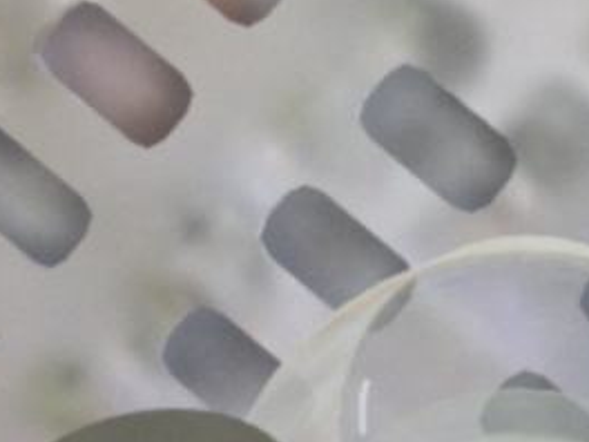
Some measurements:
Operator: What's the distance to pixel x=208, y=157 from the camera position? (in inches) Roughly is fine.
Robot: 12
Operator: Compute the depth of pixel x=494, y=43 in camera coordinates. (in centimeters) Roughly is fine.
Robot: 29
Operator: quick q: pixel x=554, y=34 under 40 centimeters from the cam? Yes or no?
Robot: yes
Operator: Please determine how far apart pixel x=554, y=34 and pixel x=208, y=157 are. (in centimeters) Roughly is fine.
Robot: 5
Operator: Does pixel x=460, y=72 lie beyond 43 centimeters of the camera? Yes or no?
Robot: no
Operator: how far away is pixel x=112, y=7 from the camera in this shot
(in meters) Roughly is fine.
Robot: 0.30
